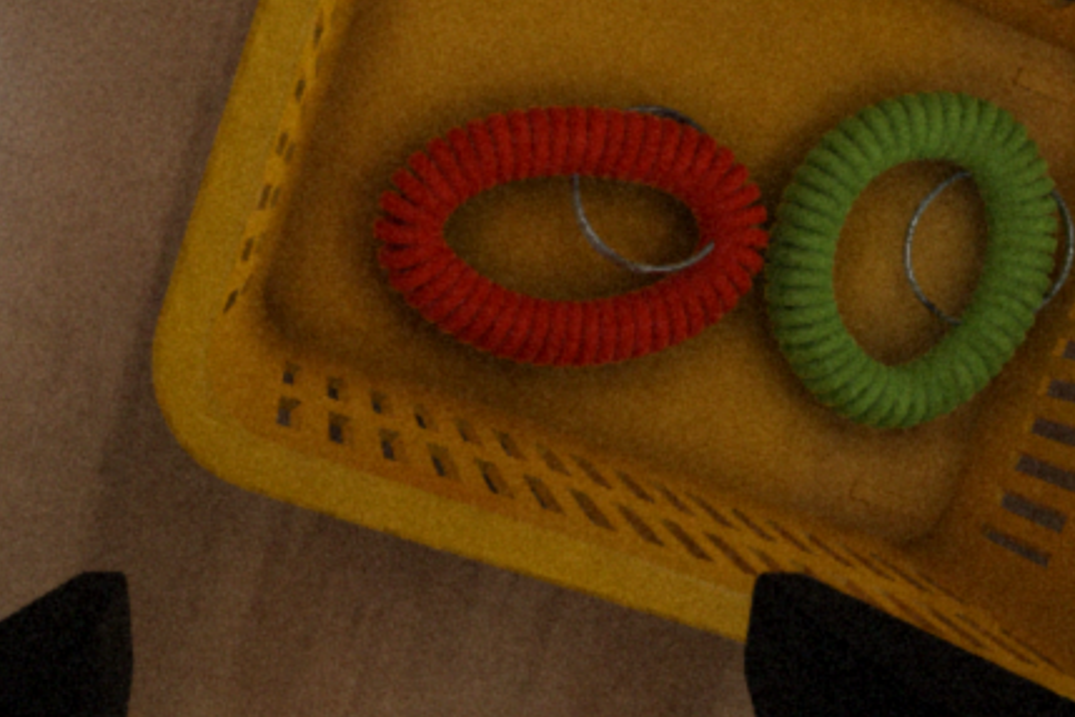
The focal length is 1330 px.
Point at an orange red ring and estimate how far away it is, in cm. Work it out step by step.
Location: (605, 136)
Edge pixels: (373, 236), (769, 236)
Apparent size = 769 - 373 = 396 px
Actual size ~ 6.1 cm
Distance = focal length * actual size / apparent size = 1330 * 6.1 / 396 = 20.5 cm
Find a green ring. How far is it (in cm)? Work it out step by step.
Location: (996, 342)
Edge pixels: (794, 370), (1026, 138)
Apparent size = sqrt((1026 - 794)**2 + (370 - 138)**2) = 328 px
Actual size ~ 5.0 cm
Distance = focal length * actual size / apparent size = 1330 * 5.0 / 328 = 20.3 cm
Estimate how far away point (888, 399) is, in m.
0.213
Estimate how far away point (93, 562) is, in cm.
21.3
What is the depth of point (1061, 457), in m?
0.211
